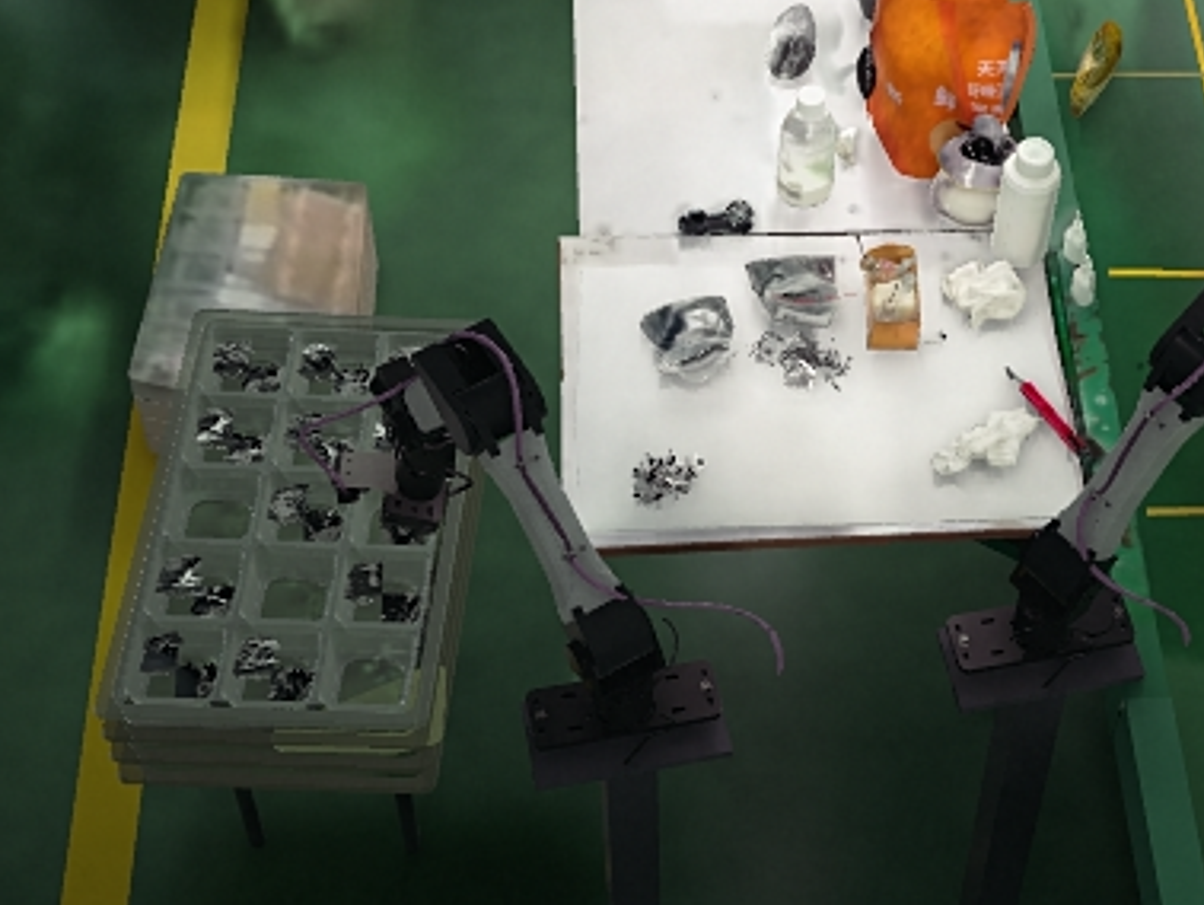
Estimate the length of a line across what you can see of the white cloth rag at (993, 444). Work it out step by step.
Physical size ≈ 12.2 cm
Endpoints: (951, 474), (1032, 417)
Size in the image = sqrt((1032 - 951)^2 + (474 - 417)^2) = 99 px
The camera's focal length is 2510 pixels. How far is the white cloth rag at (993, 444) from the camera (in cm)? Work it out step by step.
Depth = focal length * physical size / size in the image = 2510 * 12.2 / 99 = 309.3 cm
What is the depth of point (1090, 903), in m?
3.398
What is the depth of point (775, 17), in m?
3.316
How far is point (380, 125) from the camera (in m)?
4.124
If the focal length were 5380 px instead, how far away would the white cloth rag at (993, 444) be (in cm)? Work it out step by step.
Depth = focal length * physical size / size in the image = 5380 * 12.2 / 99 = 663.0 cm
